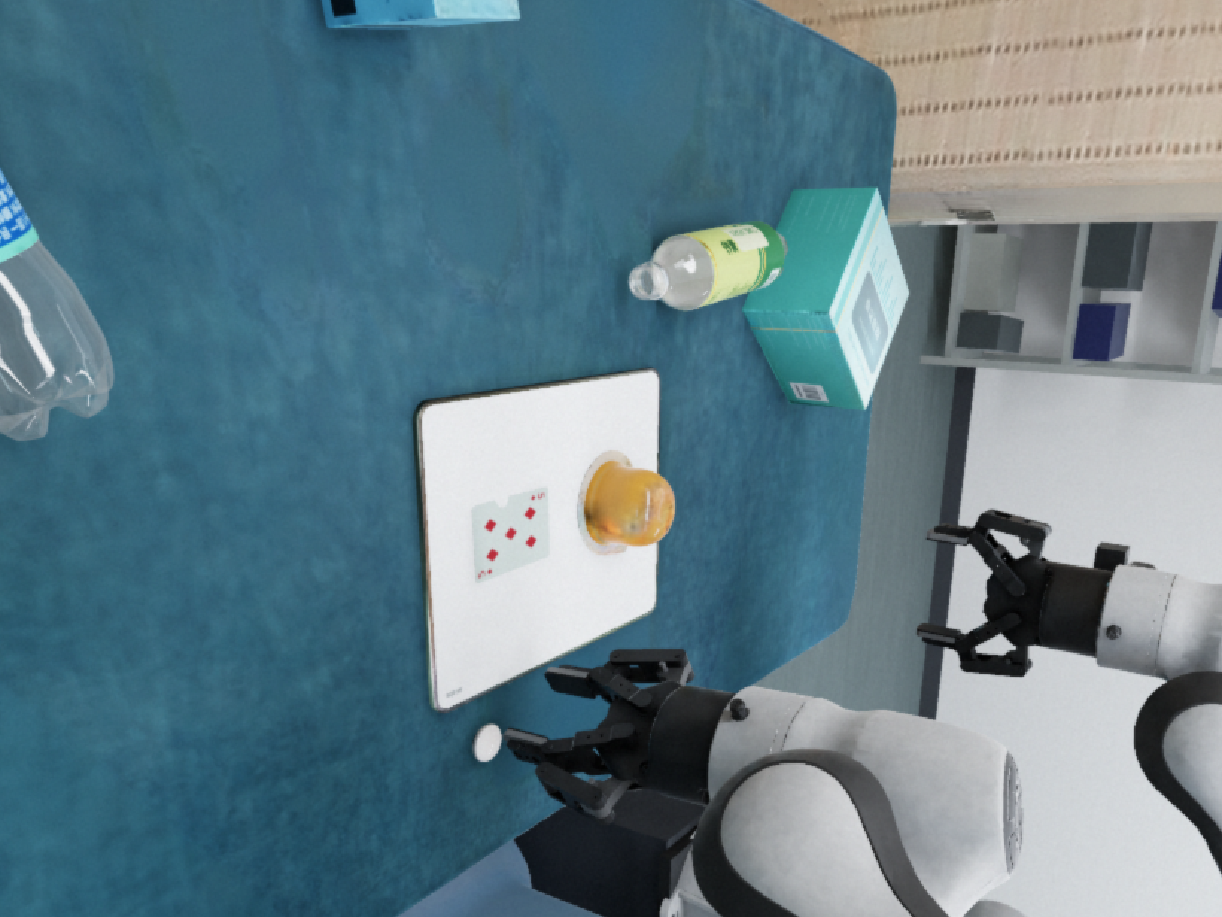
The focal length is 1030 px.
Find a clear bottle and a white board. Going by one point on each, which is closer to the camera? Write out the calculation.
Clear bottle: pixel (668, 278), depth ≈ 81.9 cm
White board: pixel (452, 467), depth ≈ 70.0 cm
Comparison: 70.0 < 81.9
Closer to the camera: white board
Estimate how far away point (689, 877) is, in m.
1.099
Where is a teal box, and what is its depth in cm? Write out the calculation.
Pixel: (842, 351)
Opposite edges: (788, 401), (867, 188)
Apparent size = √((867 − 788)² + (401 − 188)²) = 227 px
Real size ≈ 23.2 cm
Distance from the camera = focal length × real size ÷ apparent size = 1030 × 23.2 ÷ 227 = 105.3 cm
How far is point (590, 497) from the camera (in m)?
0.836
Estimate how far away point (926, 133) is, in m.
1.314
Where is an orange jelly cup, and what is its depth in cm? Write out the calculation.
Pixel: (625, 506)
Opposite edges: (578, 502), (674, 502)
Apparent size = 674 − 578 = 96 px
Real size ≈ 7.9 cm
Distance from the camera = focal length × real size ÷ apparent size = 1030 × 7.9 ÷ 96 = 84.8 cm
